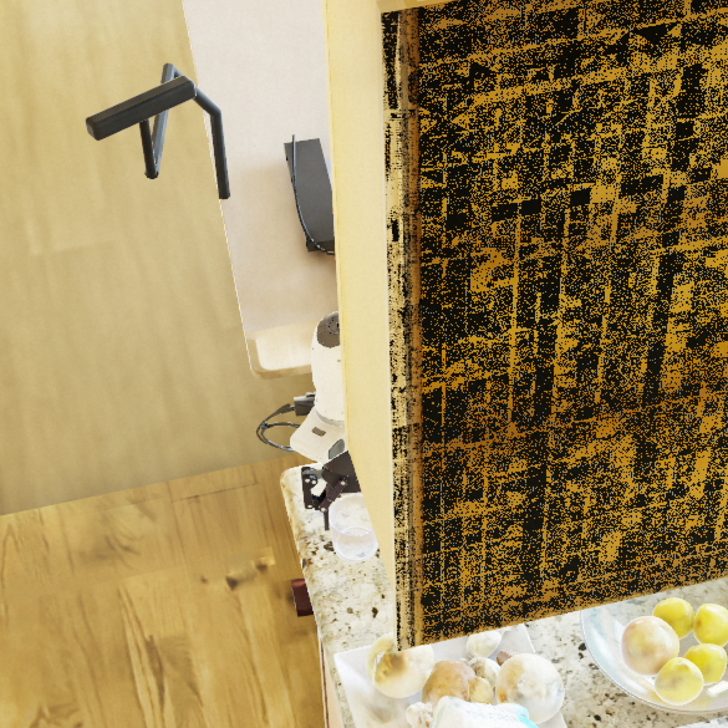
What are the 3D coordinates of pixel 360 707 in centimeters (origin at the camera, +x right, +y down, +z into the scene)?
(-0.5, 47.0, 271.6)

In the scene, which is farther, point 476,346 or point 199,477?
point 199,477

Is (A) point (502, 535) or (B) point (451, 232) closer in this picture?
(B) point (451, 232)

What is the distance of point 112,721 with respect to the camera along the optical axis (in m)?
3.787

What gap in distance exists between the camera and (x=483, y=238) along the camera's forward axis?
178.2cm

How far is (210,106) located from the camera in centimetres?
332.1

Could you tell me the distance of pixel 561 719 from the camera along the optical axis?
2689mm

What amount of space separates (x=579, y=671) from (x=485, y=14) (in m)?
1.393

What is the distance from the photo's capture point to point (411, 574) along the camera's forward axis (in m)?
2.137

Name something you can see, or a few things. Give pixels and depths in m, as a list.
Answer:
- pale onion (539, 697): 2.643 m
- yellow fruit (678, 688): 2.656 m
- yellow lemon (712, 631): 2.725 m

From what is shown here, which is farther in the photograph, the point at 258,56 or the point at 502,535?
the point at 258,56

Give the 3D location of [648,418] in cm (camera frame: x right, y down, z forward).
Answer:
(29.3, 5.6, 204.3)

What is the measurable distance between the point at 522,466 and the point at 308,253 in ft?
4.640

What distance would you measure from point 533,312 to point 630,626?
0.970 m

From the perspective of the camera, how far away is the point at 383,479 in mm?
2180

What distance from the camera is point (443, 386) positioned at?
6.310ft

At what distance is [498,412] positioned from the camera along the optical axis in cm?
196.5

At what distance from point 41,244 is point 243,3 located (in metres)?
1.027
